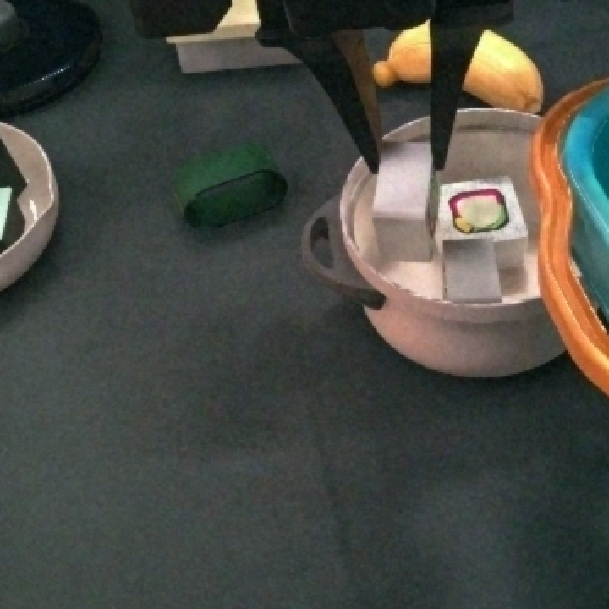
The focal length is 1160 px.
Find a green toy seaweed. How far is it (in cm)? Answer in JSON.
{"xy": [244, 195], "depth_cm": 57.1}
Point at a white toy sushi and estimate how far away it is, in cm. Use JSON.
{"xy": [408, 173], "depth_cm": 46.1}
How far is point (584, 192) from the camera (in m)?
0.38
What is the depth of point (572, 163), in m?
0.39
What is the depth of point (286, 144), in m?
0.59
